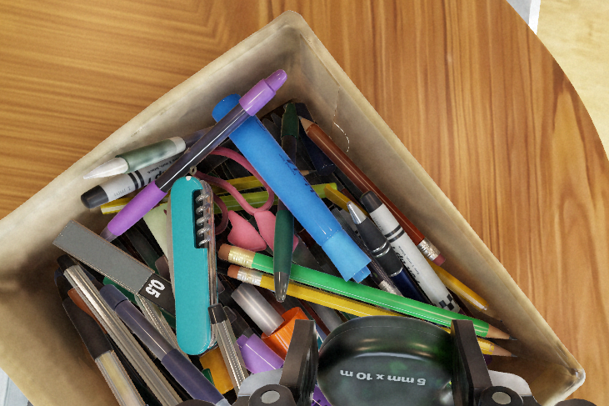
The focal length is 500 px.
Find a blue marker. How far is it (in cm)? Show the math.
Position in the image: (292, 185)
Edges: (273, 191), (298, 170)
Apparent size = √((298 - 273)² + (191 - 170)²) = 33 px
Actual size ≈ 1.8 cm
Distance from the camera = focal length · actual size / apparent size = 500 · 1.8 / 33 = 27.3 cm
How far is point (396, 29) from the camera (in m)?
0.355
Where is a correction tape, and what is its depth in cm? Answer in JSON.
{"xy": [386, 383], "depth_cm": 18.0}
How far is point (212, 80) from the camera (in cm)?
23.8
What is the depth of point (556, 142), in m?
0.367
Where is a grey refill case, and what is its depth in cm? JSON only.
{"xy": [161, 288], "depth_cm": 27.2}
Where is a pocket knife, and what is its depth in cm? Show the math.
Position in the image: (199, 242)
Edges: (187, 176), (196, 354)
Apparent size = √((196 - 187)² + (354 - 176)²) = 178 px
Actual size ≈ 9.1 cm
Distance from the camera = focal length · actual size / apparent size = 500 · 9.1 / 178 = 25.6 cm
